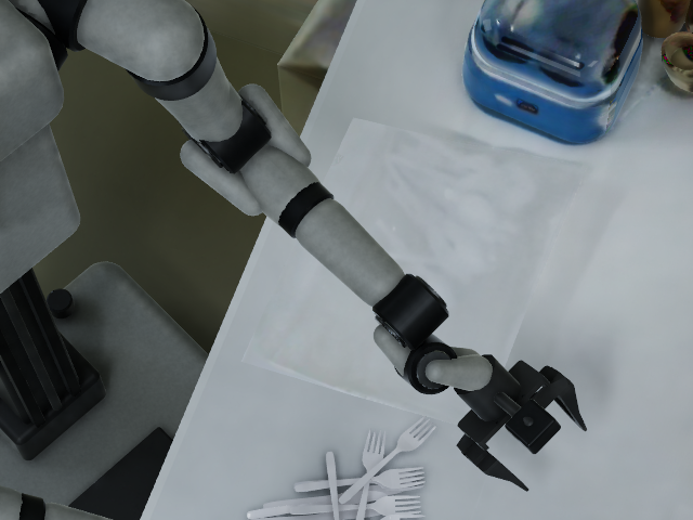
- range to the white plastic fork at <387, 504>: 2.08 metres
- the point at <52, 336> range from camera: 2.43 metres
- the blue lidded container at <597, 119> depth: 2.23 metres
